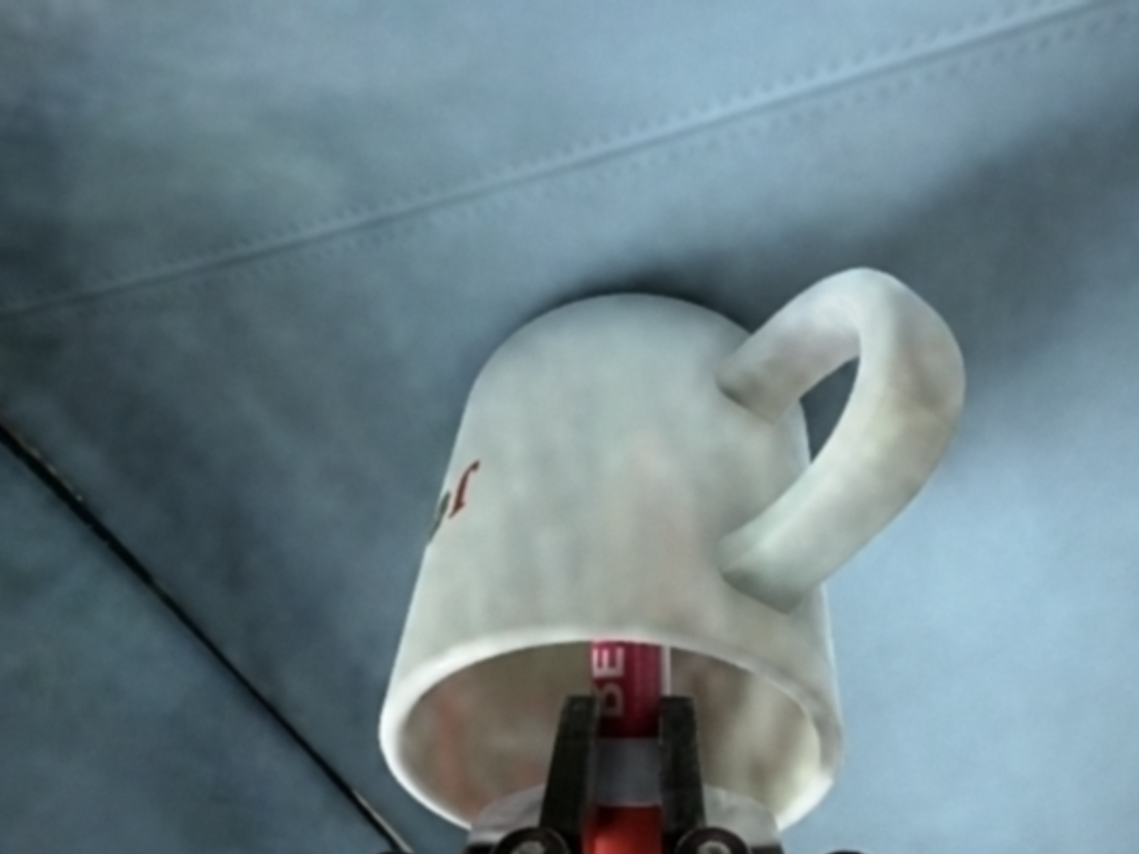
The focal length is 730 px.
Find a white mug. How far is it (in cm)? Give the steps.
Pixel: (654, 433)
Edges: (444, 484), (826, 593)
Size in the image = √((826 - 444)² + (593 - 484)²) = 397 px
True size ≈ 8.2 cm
Distance = focal length × true size / size in the image = 730 × 8.2 / 397 = 15.1 cm
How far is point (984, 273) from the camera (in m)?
0.176
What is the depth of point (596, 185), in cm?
16.3
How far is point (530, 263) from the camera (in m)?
0.179
